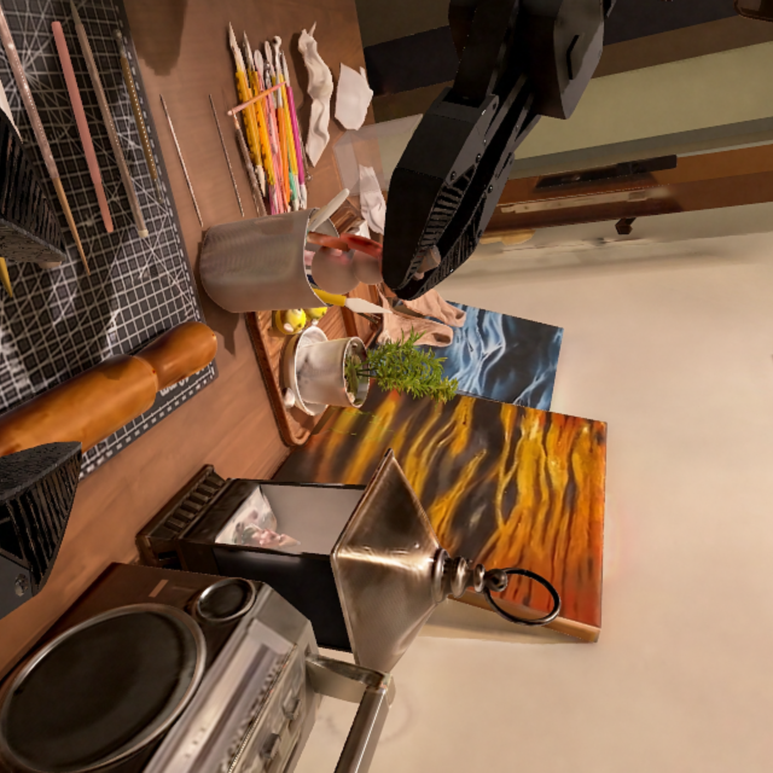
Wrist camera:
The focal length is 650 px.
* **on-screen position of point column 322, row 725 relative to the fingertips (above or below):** below
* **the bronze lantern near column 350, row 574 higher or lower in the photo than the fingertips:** lower
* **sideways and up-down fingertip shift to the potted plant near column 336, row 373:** 5.7 cm to the right, then 3.2 cm down
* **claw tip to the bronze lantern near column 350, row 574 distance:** 24.7 cm
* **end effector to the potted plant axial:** 44.3 cm
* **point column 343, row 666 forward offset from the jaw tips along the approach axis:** 16.3 cm
